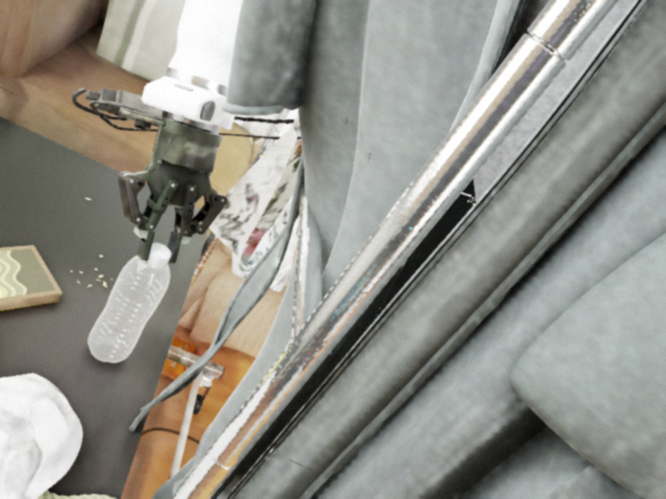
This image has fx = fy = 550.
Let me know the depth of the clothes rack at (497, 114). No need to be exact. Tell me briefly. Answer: About 26 centimetres from the camera.
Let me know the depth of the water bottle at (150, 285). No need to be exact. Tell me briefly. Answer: About 69 centimetres from the camera.
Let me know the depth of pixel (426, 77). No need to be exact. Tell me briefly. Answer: About 35 centimetres from the camera.
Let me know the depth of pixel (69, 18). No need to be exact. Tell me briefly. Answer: About 137 centimetres from the camera.
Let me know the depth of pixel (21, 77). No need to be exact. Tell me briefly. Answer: About 119 centimetres from the camera.
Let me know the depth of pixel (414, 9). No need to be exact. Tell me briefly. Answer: About 34 centimetres from the camera.
